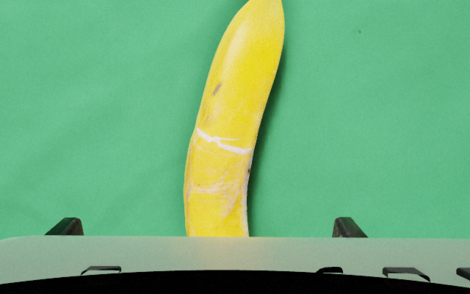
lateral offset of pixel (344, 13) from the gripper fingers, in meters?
right 0.067m
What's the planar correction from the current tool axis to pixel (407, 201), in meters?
right 0.105m, then down 0.035m
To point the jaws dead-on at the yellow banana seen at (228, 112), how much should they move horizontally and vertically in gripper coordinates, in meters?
right 0.006m, then up 0.022m
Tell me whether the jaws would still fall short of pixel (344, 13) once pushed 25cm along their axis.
no
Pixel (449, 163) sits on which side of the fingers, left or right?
right
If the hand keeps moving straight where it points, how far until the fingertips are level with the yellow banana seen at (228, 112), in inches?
2.4in
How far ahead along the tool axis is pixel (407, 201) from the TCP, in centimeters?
7.0cm
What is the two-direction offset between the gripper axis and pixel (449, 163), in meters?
right 0.127m, then down 0.015m
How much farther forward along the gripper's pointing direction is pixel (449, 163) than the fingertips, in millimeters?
78mm
